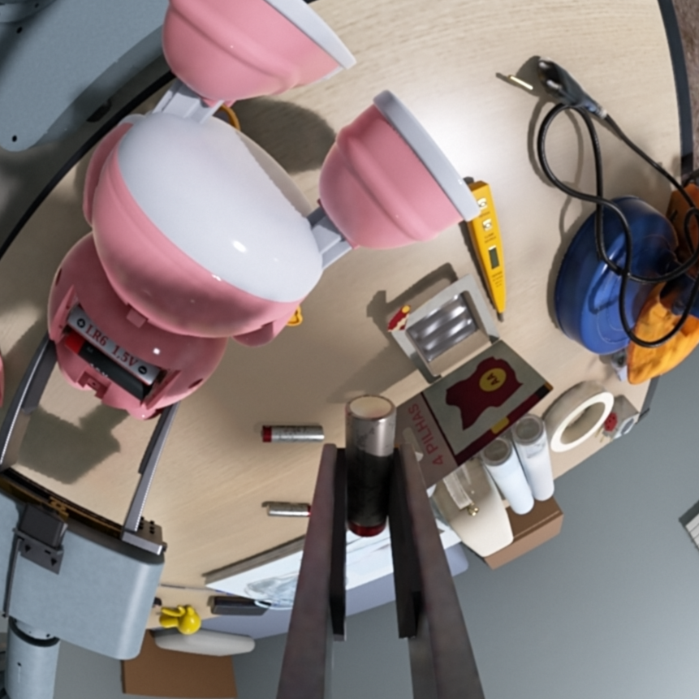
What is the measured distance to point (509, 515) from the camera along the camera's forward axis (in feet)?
5.00

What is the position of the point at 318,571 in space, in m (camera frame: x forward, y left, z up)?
(0.065, 0.007, -0.046)

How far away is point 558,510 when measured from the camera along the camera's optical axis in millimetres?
1416

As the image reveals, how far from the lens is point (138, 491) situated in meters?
0.18

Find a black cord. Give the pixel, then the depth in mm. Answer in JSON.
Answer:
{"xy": [557, 82], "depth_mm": 143}

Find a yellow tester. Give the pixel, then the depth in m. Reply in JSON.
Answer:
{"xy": [487, 252], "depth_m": 0.218}

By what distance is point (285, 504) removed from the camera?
0.35 metres

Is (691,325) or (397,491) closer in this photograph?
(397,491)

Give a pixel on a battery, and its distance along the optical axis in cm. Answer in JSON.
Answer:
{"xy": [362, 437], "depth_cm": 9.3}

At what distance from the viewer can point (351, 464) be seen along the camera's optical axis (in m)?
0.10

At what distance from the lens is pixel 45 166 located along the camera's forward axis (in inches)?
24.60

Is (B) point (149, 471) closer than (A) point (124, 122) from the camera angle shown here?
No

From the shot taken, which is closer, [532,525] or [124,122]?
[124,122]

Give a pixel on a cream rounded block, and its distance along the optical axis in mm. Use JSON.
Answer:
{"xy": [469, 489], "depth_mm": 369}

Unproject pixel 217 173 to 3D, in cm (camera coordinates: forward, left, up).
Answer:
(8.0, 3.3, 4.5)

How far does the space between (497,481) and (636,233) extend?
312mm

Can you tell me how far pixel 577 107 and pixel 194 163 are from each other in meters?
0.23

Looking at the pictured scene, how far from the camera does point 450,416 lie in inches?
9.37

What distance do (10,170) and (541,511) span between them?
2.42 meters

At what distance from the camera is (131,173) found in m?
0.07

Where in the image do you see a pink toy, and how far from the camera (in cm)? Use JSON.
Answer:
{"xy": [179, 256], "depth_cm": 8.1}
